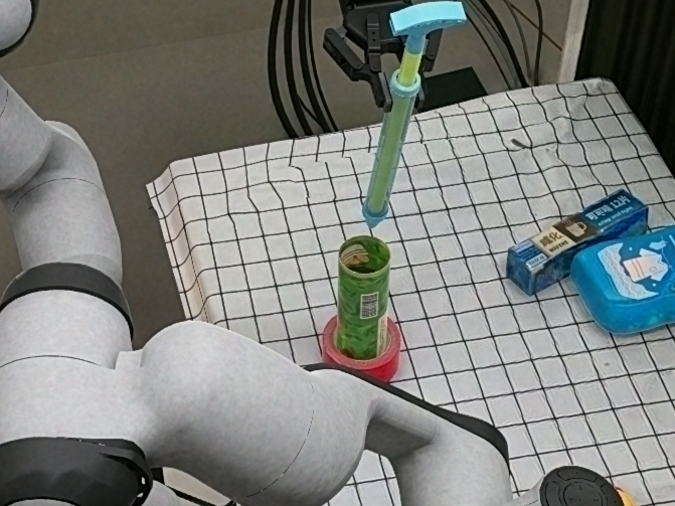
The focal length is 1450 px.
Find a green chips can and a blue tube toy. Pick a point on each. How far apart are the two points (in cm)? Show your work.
Green chips can: at (369, 253), depth ≈ 179.0 cm
Blue tube toy: at (381, 176), depth ≈ 161.6 cm
Offset across the image ≈ 8.7 cm
Depth offset = 179.0 - 161.6 = 17.4 cm
Distance = √(offset across the image² + depth offset²) = √(8.7² + 17.4²) = 19.5 cm
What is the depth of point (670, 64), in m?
2.51
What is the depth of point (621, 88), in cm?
264.7
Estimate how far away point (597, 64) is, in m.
2.67
